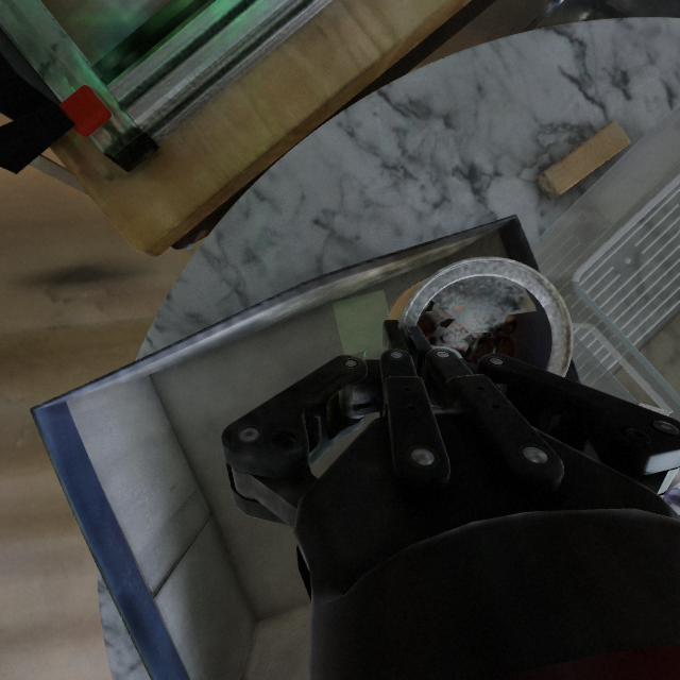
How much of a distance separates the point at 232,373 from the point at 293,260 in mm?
119

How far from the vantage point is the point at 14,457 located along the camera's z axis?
1.06 meters

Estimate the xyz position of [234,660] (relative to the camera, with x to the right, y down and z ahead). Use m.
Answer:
(-0.088, 0.266, 0.272)

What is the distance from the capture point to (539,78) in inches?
11.66

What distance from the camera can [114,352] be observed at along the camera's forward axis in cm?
104.5

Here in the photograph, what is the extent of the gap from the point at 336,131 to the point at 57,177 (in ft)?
0.87

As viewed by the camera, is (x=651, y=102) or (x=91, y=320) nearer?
(x=651, y=102)

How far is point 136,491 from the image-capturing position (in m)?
0.24

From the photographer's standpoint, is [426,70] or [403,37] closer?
[426,70]

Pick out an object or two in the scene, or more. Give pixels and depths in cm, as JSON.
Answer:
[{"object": "tan block", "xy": [584, 164], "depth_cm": 28.7}]

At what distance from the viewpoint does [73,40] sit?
31.5 cm

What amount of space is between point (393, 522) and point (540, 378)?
7.6 centimetres

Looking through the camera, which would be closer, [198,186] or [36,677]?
[198,186]

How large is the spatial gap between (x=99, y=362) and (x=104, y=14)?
0.99 metres

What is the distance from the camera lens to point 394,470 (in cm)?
7.4

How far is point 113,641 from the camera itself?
0.32 m

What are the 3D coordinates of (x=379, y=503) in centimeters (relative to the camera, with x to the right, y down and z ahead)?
(0.9, 3.5, 7.0)

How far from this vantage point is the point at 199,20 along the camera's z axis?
0.28 meters
